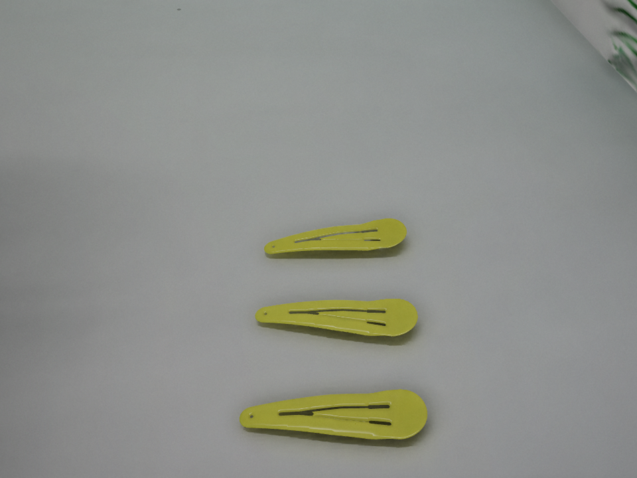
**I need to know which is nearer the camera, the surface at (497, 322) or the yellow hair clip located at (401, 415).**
the yellow hair clip located at (401, 415)

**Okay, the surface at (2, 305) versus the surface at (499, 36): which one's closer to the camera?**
the surface at (2, 305)

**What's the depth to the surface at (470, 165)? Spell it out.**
two hundred nineteen millimetres

